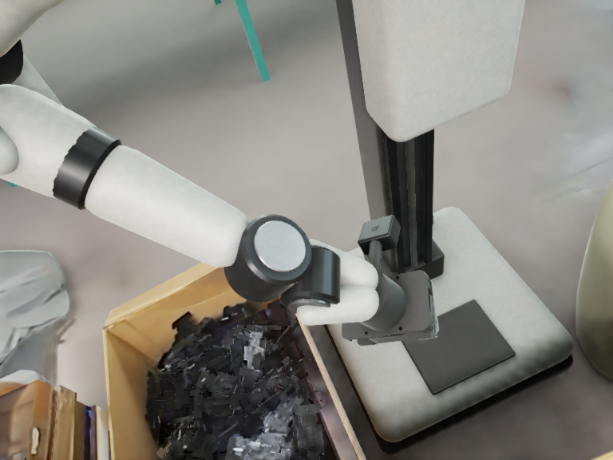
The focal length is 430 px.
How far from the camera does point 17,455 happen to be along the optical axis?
738mm

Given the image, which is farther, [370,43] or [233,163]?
[233,163]

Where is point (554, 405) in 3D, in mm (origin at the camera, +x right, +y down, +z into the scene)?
(582, 412, 1020)

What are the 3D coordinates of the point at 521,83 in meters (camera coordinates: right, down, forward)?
(0.850, -0.579, 1.715)

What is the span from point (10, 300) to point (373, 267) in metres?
1.539

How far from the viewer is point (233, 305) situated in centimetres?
115.3

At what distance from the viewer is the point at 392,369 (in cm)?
95.9

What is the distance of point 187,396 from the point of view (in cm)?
100.2

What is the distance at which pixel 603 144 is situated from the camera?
144.7 centimetres

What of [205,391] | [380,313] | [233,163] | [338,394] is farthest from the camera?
[233,163]

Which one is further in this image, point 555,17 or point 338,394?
point 555,17

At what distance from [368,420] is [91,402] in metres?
0.829

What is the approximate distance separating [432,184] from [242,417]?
60.2 cm

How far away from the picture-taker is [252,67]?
7.284 feet

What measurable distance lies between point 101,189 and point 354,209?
1.230 m

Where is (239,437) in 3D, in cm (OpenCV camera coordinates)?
(-13.8, 42.4, 88.9)

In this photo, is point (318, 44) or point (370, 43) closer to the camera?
point (370, 43)

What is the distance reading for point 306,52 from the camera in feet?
7.212

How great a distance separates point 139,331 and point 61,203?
3.697 feet

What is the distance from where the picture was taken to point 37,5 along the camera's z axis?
270mm

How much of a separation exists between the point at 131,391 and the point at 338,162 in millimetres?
1062

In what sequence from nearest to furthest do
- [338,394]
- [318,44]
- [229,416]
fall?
[229,416]
[338,394]
[318,44]

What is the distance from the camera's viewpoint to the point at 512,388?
0.967 m
